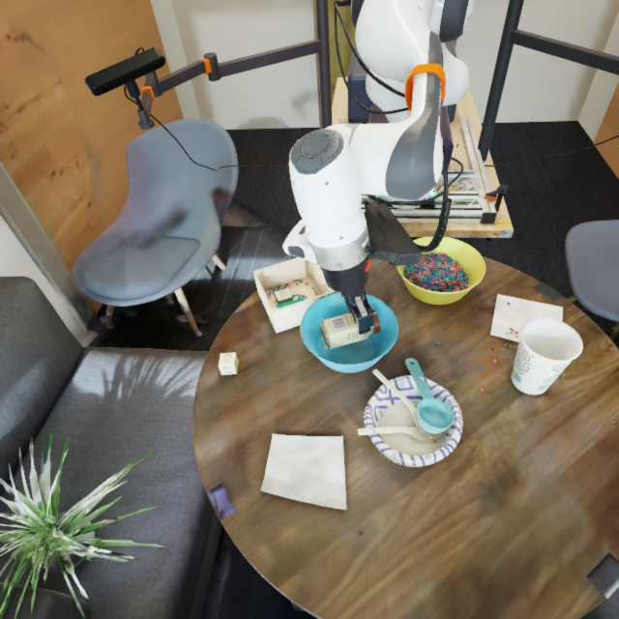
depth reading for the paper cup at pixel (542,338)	739 millimeters
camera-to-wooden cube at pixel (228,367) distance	803 millimeters
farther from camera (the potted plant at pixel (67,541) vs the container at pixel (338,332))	The potted plant
